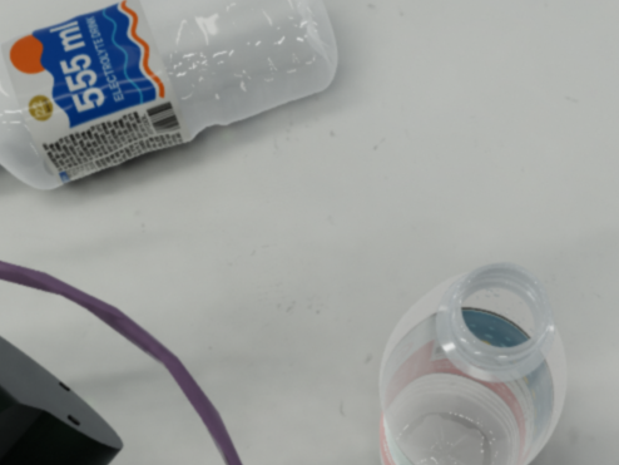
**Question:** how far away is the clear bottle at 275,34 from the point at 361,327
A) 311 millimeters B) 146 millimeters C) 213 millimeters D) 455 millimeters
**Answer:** B

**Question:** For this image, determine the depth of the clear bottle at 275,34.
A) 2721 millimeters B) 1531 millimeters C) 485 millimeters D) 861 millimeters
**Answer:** C

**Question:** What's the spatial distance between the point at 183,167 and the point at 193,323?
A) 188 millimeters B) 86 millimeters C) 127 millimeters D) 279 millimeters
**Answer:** B

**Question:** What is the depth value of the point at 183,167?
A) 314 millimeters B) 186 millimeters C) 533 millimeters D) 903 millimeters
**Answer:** C

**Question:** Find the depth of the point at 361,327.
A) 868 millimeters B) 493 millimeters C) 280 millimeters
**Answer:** B

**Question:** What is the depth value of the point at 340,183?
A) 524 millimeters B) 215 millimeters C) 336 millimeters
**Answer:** A

